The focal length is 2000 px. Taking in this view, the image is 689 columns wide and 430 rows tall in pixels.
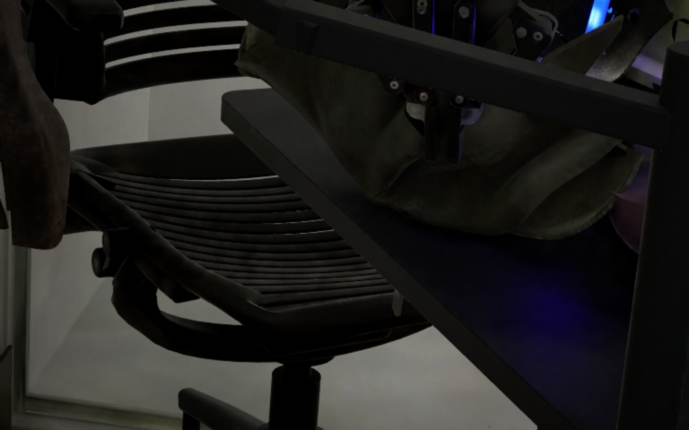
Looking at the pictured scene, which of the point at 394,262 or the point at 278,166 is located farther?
the point at 278,166

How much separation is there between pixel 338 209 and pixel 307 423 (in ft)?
2.695

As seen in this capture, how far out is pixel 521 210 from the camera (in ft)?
3.991

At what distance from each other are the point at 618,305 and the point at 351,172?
22.3cm

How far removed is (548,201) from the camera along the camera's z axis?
1236 millimetres

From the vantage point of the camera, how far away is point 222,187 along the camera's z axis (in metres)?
2.122

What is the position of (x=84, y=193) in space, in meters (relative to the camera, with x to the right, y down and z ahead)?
(-0.256, -0.021, 1.974)

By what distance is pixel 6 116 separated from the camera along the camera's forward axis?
1.786m

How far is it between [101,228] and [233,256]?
0.130 meters

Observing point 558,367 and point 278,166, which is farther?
point 278,166

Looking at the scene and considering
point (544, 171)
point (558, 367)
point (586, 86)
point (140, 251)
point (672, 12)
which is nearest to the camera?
point (586, 86)

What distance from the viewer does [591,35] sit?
4.257ft

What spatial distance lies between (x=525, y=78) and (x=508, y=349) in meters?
0.239

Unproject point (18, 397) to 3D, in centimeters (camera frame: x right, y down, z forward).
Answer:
(-41.5, 23.2, 255.0)

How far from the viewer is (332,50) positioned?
3.078 ft

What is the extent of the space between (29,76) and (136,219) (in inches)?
7.79

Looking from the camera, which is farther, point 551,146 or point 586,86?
point 551,146

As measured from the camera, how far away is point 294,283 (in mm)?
1844

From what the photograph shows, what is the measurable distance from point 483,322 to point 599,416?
0.402ft

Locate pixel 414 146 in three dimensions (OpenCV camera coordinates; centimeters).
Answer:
(4.3, -4.2, 122.8)

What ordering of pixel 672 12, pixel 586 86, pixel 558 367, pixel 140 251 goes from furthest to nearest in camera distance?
pixel 140 251
pixel 672 12
pixel 558 367
pixel 586 86

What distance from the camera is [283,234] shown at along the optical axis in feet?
6.641

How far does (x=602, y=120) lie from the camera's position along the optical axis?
0.936 m
